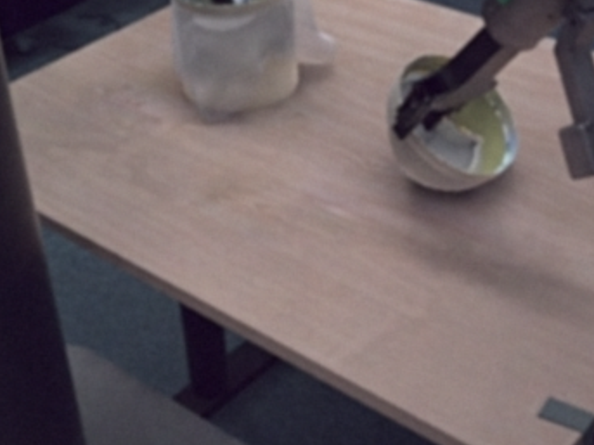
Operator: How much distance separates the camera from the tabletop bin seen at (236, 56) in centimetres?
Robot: 120.0 cm
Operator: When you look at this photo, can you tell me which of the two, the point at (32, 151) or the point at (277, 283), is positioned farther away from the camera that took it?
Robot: The point at (32, 151)
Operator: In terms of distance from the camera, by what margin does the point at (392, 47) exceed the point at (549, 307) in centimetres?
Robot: 40.2 cm
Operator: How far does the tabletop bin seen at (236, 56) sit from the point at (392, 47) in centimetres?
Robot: 24.8 cm
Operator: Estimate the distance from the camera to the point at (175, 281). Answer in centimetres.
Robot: 102.5 cm
